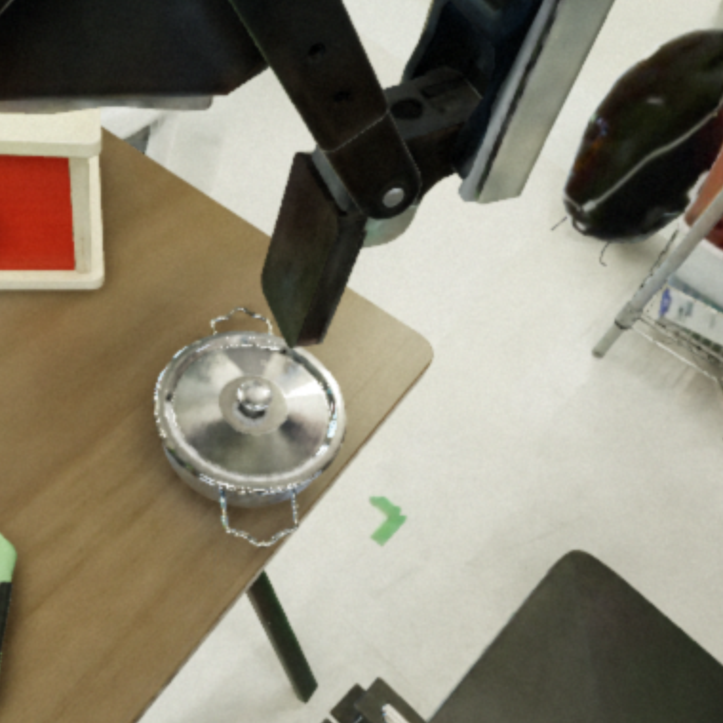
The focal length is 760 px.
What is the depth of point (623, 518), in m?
1.30
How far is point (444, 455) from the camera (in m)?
1.31
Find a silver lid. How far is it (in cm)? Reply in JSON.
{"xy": [271, 442], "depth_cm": 37.8}
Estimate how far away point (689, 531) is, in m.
1.31
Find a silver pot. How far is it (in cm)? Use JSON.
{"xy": [263, 501], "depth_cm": 37.9}
